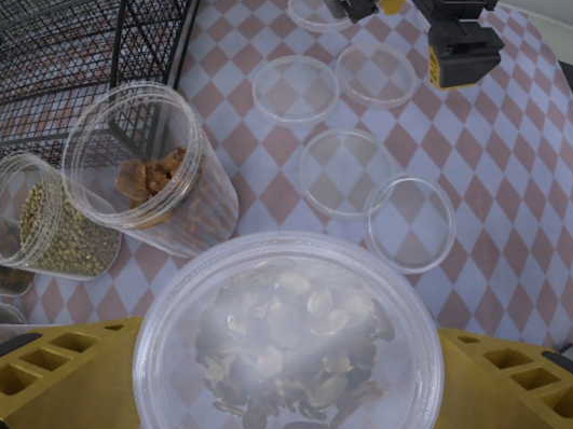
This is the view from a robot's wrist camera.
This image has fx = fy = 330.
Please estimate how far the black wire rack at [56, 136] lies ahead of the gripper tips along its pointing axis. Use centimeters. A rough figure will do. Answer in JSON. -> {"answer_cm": 14}
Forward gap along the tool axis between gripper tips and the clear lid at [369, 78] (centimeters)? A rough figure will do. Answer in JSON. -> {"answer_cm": 26}
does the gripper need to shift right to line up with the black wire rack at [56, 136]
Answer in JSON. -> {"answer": false}
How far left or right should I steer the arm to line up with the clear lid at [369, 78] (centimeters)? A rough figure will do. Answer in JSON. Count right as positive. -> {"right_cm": 7}
